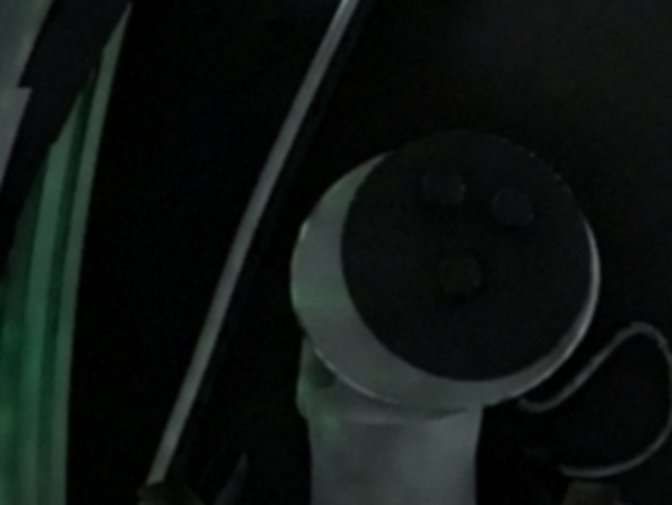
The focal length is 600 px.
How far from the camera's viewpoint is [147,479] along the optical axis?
0.552 ft

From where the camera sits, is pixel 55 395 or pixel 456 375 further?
pixel 55 395

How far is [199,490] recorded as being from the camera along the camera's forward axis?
119 millimetres

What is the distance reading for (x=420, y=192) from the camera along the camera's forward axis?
0.455 feet

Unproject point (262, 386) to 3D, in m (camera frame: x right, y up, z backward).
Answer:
(-0.023, -0.041, -0.178)

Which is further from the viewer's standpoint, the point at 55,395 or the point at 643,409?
the point at 55,395

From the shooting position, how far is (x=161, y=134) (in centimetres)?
19.9

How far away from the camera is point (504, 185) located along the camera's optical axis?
0.135 meters

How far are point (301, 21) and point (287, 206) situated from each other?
66 mm

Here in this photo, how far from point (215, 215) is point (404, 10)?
9.7 centimetres

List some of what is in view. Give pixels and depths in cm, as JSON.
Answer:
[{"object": "hand controller", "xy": [411, 314], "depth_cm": 13.3}]

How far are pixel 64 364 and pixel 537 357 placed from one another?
14.7 cm

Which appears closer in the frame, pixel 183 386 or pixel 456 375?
pixel 456 375

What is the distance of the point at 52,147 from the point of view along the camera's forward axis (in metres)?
0.179

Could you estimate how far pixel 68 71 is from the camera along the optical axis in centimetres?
17.5

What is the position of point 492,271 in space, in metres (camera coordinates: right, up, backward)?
(0.035, -0.004, -0.131)

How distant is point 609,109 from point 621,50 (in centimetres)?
2.4

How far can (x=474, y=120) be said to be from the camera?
0.600 feet
